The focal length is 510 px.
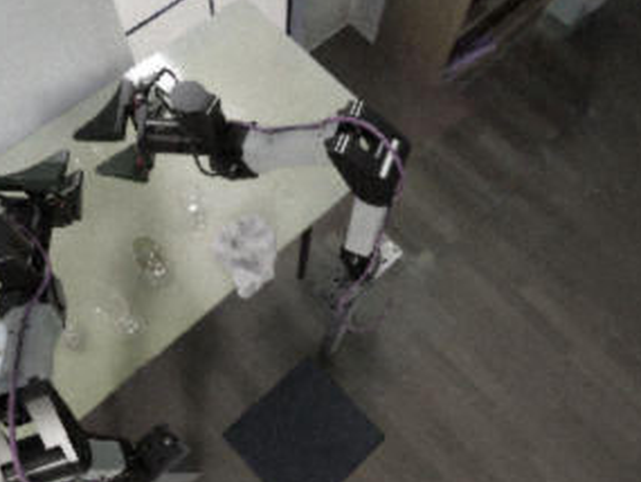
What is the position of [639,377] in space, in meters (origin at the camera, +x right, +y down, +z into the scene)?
(1.185, 0.514, 1.844)

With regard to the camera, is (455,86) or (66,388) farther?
(455,86)

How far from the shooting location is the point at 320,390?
1289 millimetres

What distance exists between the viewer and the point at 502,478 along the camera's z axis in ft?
5.396

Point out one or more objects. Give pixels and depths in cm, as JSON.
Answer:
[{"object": "white cloth", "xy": [241, 246], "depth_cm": 107.8}, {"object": "tall clear wine glass", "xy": [129, 327], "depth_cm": 101.7}]

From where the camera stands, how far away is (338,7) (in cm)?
231.4

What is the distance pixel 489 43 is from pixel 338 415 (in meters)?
1.829

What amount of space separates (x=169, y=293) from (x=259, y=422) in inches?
16.55

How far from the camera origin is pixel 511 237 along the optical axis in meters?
2.050

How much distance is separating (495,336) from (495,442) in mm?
385

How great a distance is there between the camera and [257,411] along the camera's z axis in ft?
4.111

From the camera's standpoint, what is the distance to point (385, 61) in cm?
236.2

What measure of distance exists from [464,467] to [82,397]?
1.278 metres

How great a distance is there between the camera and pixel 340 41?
2.388 m

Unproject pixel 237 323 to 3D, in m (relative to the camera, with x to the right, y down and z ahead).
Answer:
(-0.296, 0.307, 1.808)

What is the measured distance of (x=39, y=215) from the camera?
0.774m
